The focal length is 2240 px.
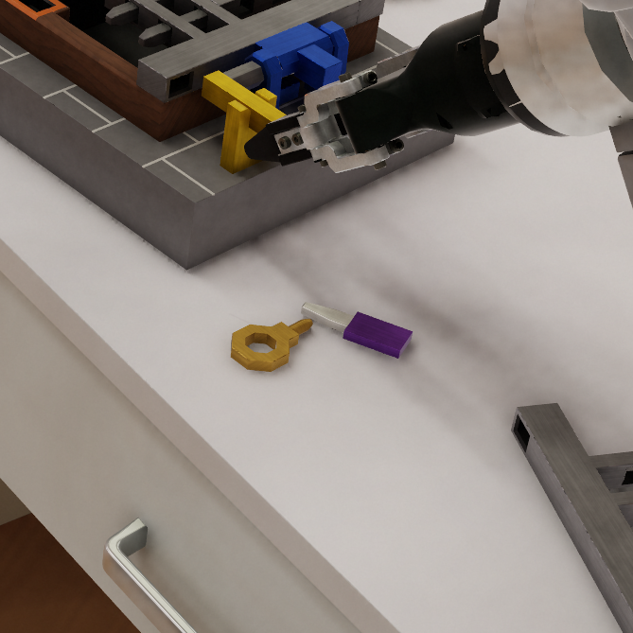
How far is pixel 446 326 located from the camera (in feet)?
3.440

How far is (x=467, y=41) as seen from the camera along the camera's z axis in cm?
89.4

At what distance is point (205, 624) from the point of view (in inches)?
39.92

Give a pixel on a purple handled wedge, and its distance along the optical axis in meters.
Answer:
(378, 331), 1.029 meters

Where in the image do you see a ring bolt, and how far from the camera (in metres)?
(277,339), 1.013 metres

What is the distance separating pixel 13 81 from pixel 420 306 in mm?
229

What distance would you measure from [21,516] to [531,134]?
36.55 inches

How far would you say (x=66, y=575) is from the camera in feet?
6.386

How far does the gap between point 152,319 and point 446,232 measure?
0.170 m

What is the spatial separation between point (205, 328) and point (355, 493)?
0.402 feet

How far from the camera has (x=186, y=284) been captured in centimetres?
104.8

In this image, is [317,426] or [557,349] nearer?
[317,426]

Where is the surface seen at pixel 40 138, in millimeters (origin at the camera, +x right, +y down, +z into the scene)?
(-135, -87, 1098)

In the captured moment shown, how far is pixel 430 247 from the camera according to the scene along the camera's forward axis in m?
1.098

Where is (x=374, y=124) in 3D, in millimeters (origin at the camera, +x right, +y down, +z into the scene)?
(24, -80, 927)

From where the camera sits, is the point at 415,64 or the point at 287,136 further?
the point at 287,136

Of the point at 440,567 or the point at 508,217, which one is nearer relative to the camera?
the point at 440,567

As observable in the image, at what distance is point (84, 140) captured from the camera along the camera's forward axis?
1073 mm

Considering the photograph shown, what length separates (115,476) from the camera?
40.95 inches
